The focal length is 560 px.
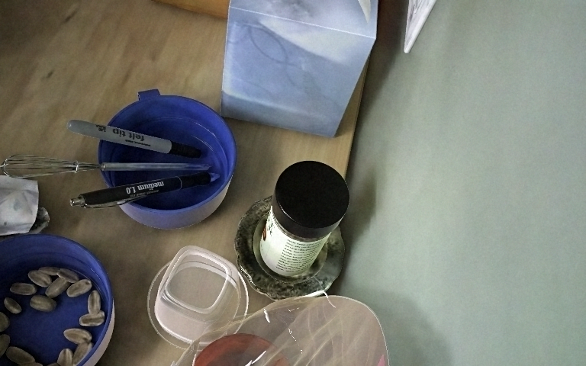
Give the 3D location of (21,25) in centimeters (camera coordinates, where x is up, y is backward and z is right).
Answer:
(15.0, -53.6, -25.9)

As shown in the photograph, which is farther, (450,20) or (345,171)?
(345,171)

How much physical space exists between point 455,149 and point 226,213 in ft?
0.861

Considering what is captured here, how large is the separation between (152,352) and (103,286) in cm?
6.2

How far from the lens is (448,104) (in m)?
0.287

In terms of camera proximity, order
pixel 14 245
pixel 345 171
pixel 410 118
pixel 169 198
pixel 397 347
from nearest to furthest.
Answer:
pixel 397 347
pixel 410 118
pixel 14 245
pixel 169 198
pixel 345 171

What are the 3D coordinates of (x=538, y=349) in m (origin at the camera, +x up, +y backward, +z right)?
(-0.046, -0.153, 0.067)

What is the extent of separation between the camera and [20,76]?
1.675 feet

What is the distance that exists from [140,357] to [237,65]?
0.240 meters

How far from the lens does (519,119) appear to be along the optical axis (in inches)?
7.84

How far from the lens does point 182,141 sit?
502mm

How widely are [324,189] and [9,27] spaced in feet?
1.195

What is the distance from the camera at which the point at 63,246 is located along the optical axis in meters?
0.409

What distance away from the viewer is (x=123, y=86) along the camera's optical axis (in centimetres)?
52.4

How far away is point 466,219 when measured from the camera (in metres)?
0.226

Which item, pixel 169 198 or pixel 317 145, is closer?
pixel 169 198

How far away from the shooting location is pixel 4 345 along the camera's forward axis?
15.78 inches
